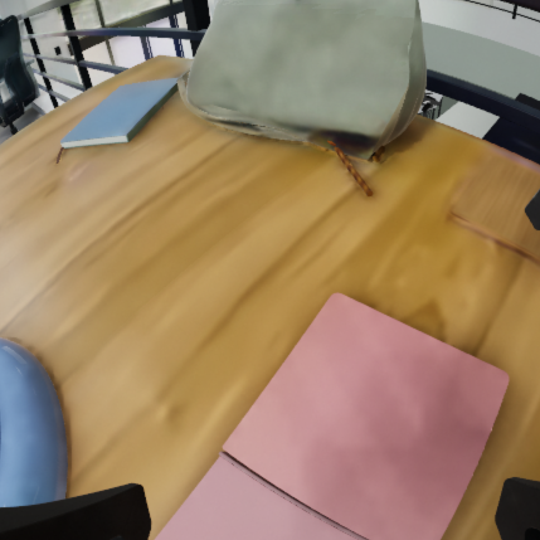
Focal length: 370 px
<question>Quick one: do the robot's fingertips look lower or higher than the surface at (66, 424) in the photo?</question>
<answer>Lower</answer>
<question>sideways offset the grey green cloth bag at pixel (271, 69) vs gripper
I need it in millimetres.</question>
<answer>Left: 49 mm</answer>
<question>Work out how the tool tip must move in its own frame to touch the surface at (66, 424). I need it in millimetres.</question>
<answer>Left: 191 mm, then down: 67 mm, then forward: 149 mm</answer>
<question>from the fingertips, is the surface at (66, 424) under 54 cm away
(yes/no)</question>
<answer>Yes</answer>
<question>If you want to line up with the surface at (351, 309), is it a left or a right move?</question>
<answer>Right</answer>
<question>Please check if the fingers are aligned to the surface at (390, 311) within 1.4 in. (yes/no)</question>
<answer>No</answer>
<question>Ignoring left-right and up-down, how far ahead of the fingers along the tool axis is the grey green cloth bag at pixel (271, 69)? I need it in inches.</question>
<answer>12.8 in</answer>
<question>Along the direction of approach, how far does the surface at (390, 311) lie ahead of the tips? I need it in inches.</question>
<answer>8.2 in</answer>
